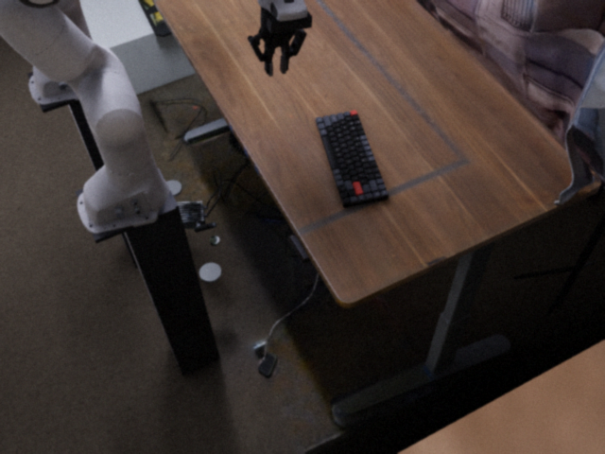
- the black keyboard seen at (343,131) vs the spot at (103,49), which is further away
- the black keyboard seen at (343,131)
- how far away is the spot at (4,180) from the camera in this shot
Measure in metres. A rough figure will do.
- 2.8 m
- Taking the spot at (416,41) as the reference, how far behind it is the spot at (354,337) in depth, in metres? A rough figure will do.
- 0.4 m
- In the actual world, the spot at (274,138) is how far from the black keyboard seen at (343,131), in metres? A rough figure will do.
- 0.2 m
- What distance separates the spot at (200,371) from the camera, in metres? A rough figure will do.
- 2.3 m
